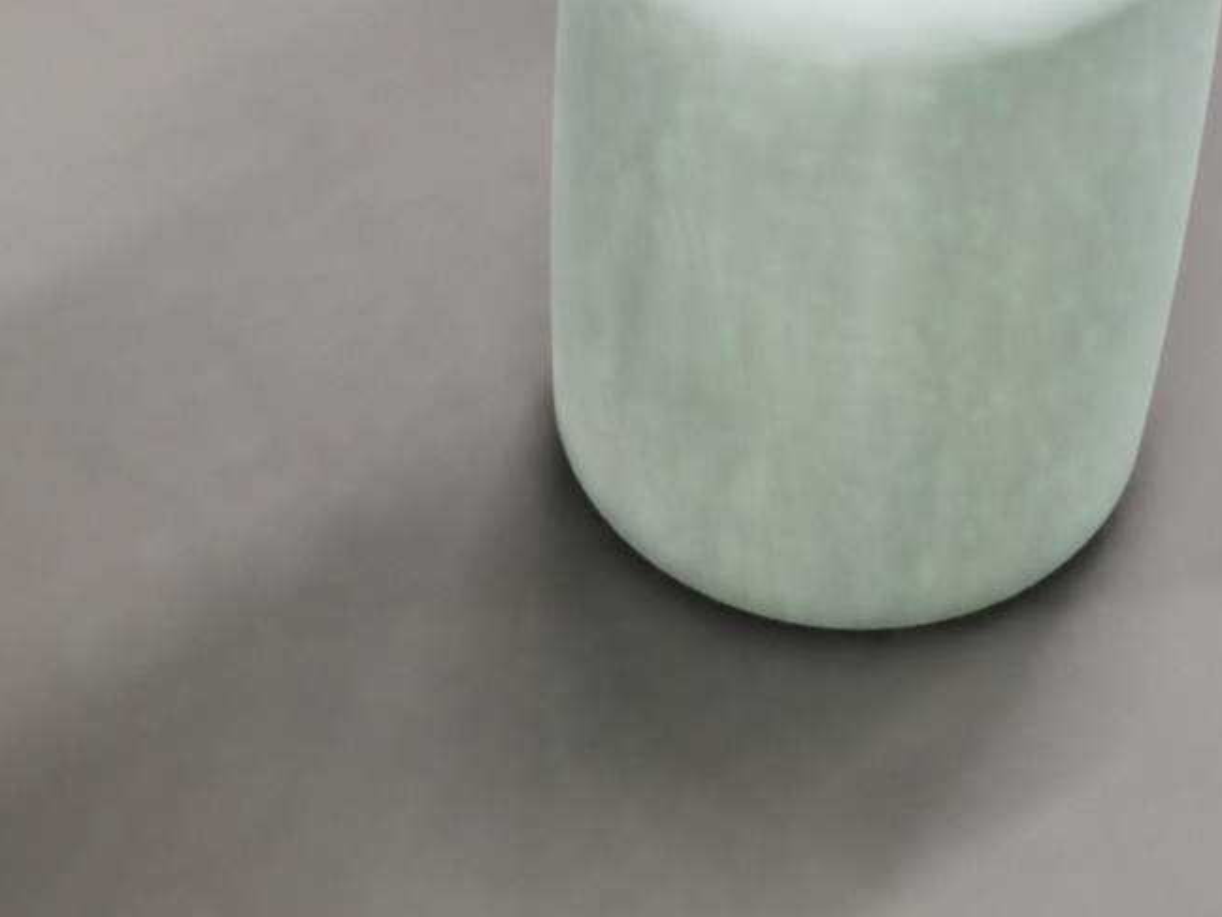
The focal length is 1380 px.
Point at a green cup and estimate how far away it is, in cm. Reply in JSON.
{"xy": [932, 151], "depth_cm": 11.2}
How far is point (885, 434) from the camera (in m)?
0.136
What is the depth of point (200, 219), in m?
0.224
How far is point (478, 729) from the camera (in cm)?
16.4
